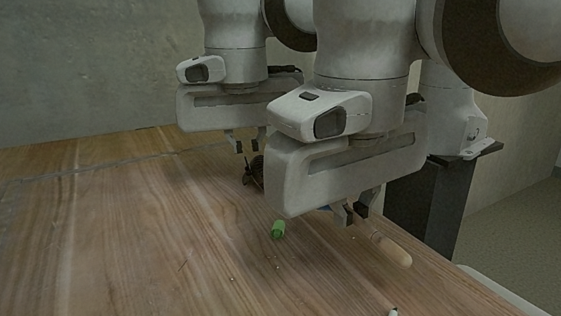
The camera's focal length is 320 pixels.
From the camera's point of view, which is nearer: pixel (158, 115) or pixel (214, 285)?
The nearer one is pixel (214, 285).
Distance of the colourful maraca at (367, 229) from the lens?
Its depth is about 335 mm.
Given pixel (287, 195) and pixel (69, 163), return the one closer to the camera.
Pixel (287, 195).
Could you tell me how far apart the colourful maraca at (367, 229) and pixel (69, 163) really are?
approx 635 mm
